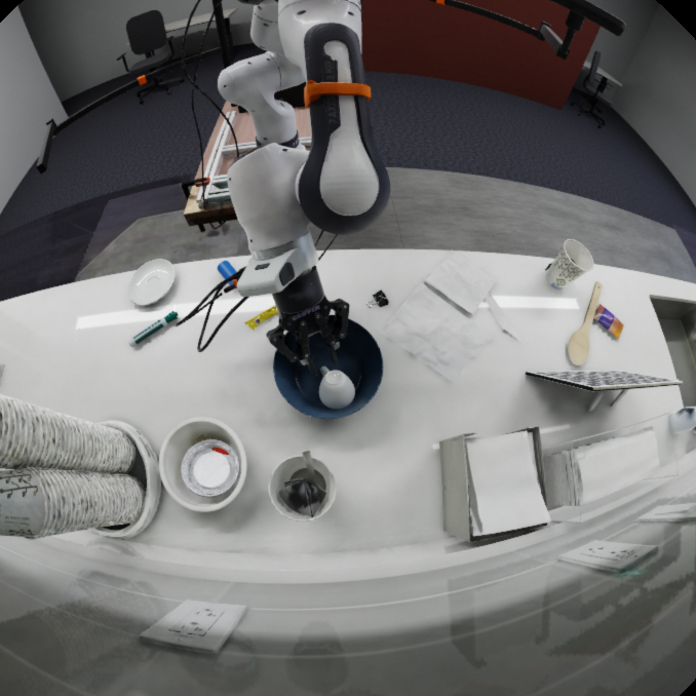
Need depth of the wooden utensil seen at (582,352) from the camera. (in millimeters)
630 mm
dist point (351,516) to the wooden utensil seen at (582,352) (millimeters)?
615 mm
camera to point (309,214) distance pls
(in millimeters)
329 mm
